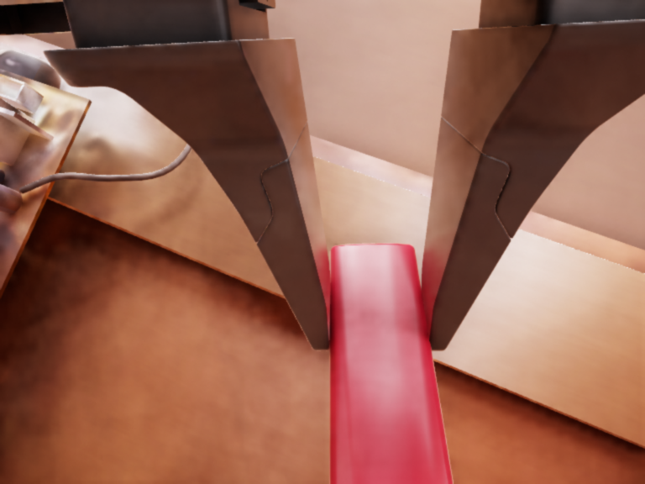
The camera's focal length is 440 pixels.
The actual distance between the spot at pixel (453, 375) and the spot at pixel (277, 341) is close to 5.9 centimetres.
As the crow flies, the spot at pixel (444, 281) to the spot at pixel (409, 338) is 1.8 centimetres.
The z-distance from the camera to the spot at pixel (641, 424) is 12.7 centimetres.
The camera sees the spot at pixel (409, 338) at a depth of 10.1 centimetres.
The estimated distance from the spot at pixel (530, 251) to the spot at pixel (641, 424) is 5.8 centimetres.
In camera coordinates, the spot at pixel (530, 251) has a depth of 13.8 centimetres.
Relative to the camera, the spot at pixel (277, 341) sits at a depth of 14.8 centimetres.
